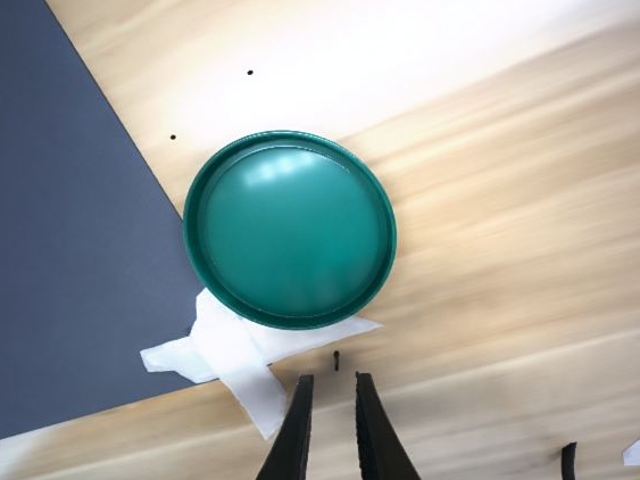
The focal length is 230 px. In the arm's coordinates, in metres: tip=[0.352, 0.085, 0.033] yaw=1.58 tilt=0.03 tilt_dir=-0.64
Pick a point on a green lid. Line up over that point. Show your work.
Green lid: pixel (290, 253)
Spot straight below the gripper: (334, 355)
Error right in the image ≈ -0.019 m
Error up in the image ≈ 0.063 m
Image right, in the arm's axes = (cos(yaw), sin(yaw)) = (cos(1.58), sin(1.58)) = (-0.009, 1.000)
Image up, in the arm's axes = (-sin(yaw), cos(yaw)) = (-1.000, -0.009)
Move = error right · image right + error up · image up = -0.019 · (-0.009, 1.000) + 0.063 · (-1.000, -0.009) = (-0.063, -0.020) m
Goal = tip + move = (0.352, 0.085) + (-0.063, -0.020) = (0.289, 0.065) m
Distance to move = √((-0.063)² + (-0.020)²) = 0.066 m
Already lined up (within 0.02 m)? 0.066 ≥ 0.02, so no
